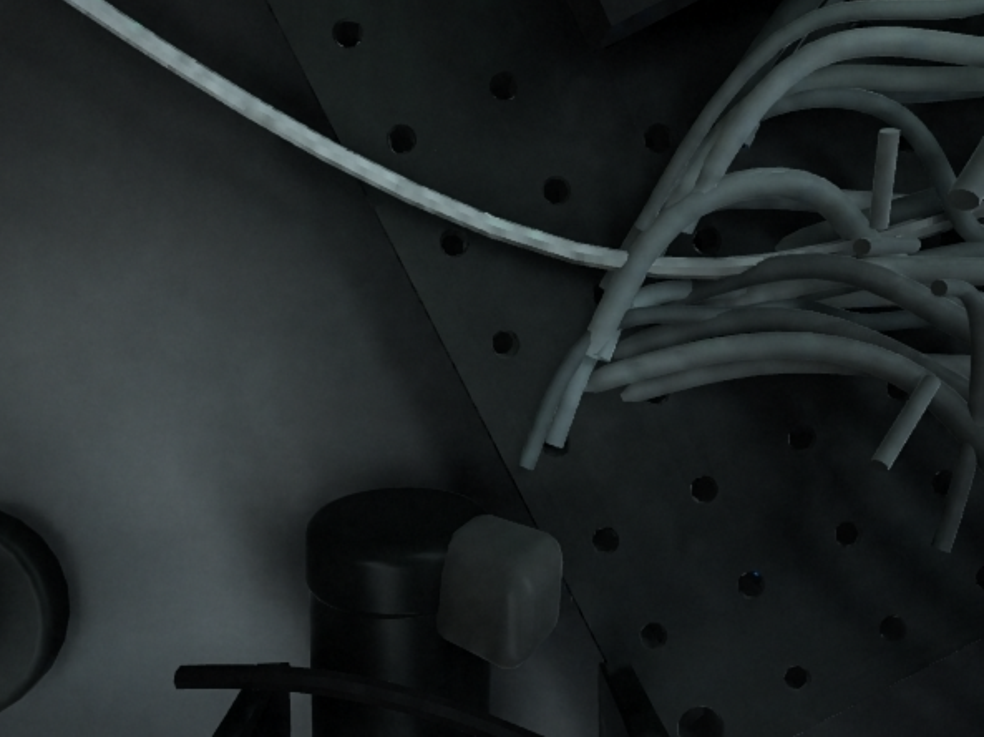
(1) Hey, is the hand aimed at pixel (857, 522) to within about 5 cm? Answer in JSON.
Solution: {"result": false}
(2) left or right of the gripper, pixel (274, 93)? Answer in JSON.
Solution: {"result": "left"}
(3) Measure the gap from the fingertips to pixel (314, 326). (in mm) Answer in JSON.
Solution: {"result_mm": 89}
